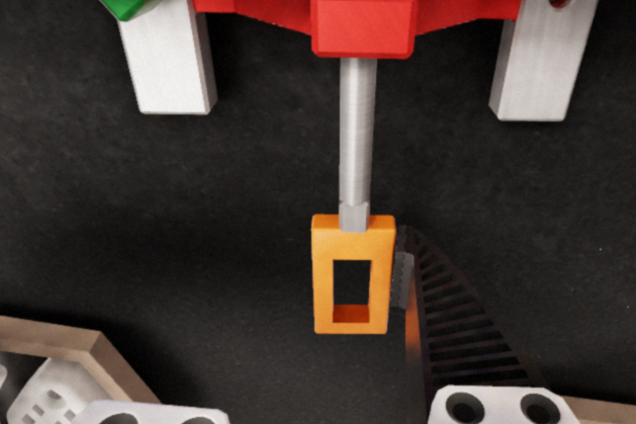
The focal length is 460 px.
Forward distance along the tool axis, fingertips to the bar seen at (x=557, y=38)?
The bar seen at (x=557, y=38) is 2.1 cm ahead.
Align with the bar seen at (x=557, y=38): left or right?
I'm going with right.
